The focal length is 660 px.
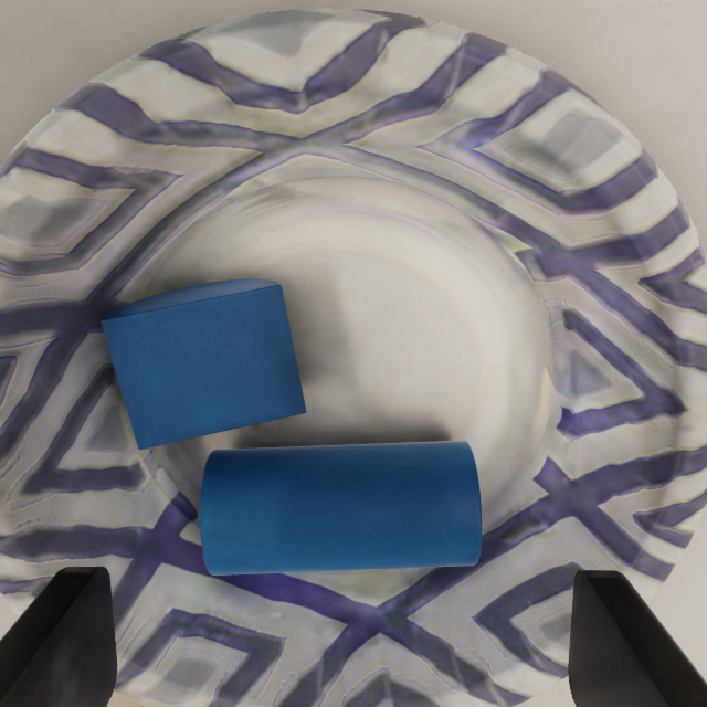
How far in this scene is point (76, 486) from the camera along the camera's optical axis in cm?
14.0

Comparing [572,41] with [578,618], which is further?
[572,41]

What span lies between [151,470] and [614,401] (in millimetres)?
108

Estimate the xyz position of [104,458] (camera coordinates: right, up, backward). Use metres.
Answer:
(-0.056, -0.024, -0.148)

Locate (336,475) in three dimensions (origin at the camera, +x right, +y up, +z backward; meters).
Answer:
(-0.004, -0.026, -0.141)

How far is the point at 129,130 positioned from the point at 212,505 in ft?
0.25

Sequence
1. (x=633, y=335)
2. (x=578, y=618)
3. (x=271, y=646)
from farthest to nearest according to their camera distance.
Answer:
(x=271, y=646)
(x=633, y=335)
(x=578, y=618)

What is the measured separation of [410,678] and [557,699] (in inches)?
2.75

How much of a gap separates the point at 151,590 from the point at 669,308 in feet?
0.41

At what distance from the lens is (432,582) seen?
0.541ft

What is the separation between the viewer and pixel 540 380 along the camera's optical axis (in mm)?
156

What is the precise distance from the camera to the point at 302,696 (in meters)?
0.15

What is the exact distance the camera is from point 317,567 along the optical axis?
0.14 m

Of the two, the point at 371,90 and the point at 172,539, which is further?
the point at 172,539

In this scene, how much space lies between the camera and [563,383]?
152 mm

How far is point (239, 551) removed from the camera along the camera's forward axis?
139 mm

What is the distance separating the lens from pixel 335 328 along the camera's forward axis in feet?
0.50
